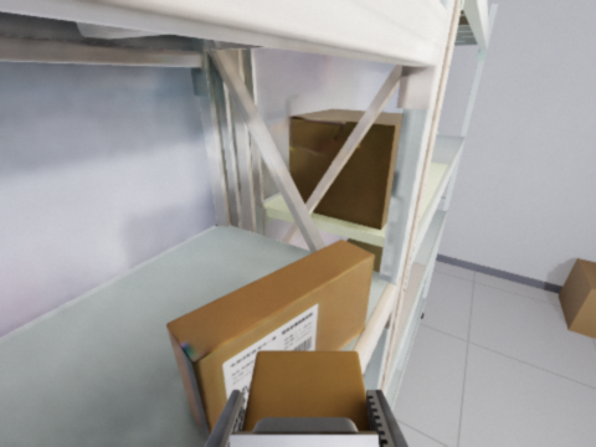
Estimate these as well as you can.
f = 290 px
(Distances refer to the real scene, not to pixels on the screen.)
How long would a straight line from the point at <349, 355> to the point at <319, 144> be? roughly 534 millimetres
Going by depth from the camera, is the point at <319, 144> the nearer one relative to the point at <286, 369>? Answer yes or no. No
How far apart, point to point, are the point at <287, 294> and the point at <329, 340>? 99 millimetres or so.
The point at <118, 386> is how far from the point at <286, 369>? Around 267 millimetres, point to point.
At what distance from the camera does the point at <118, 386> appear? Depth: 318 millimetres.
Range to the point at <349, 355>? 157 millimetres, roughly.
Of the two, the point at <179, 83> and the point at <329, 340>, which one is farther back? The point at <179, 83> is further away.
